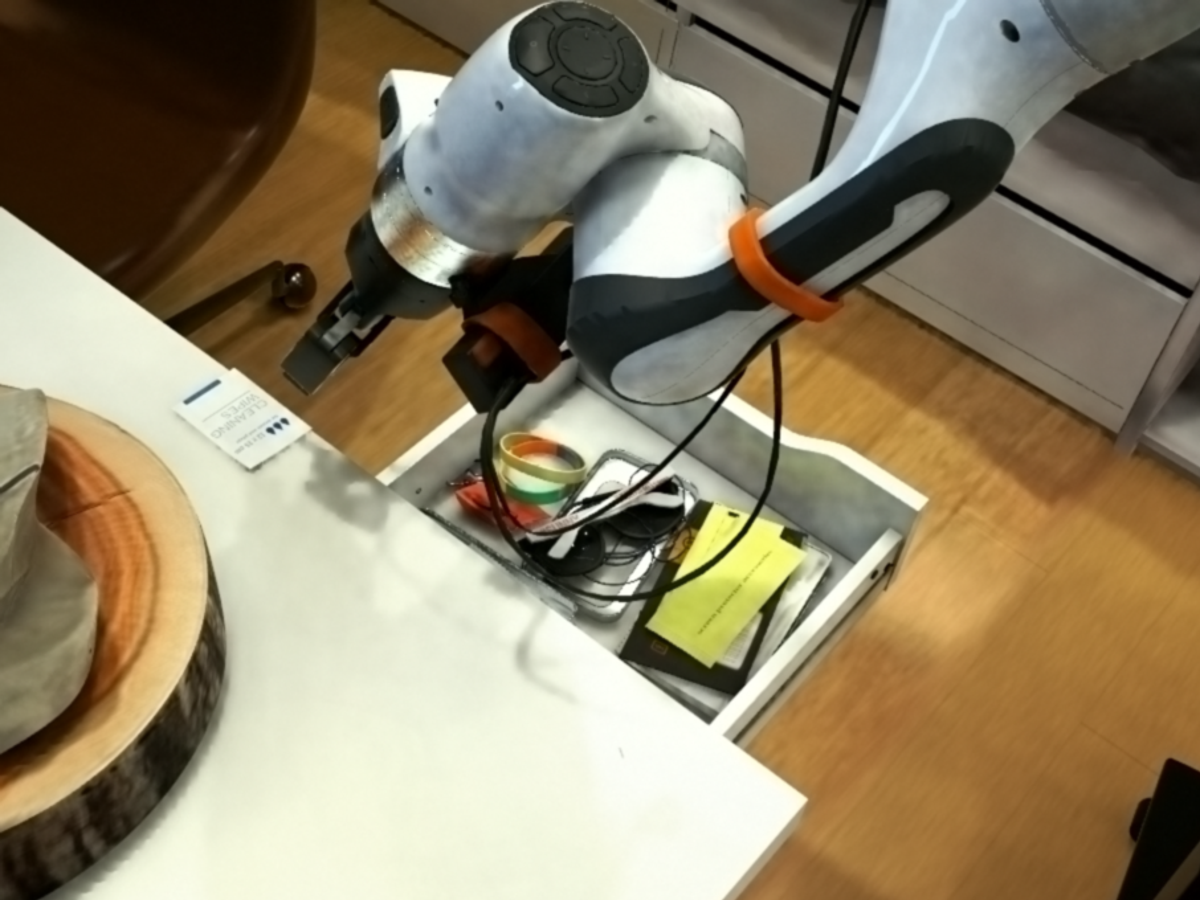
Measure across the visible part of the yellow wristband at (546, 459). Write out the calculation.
Physical size ~ 7.0 cm
Endpoints: (499, 446), (586, 470)
Apparent size = sqrt((586 - 499)**2 + (470 - 446)**2) = 90 px
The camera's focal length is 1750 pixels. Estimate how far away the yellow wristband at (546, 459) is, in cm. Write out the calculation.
Distance = focal length * physical size / apparent size = 1750 * 7.0 / 90 = 136.1 cm
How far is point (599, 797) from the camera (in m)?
1.026
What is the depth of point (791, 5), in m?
2.227
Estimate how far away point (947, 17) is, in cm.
79.0
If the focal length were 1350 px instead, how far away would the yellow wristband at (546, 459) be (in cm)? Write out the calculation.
Distance = focal length * physical size / apparent size = 1350 * 7.0 / 90 = 105.0 cm
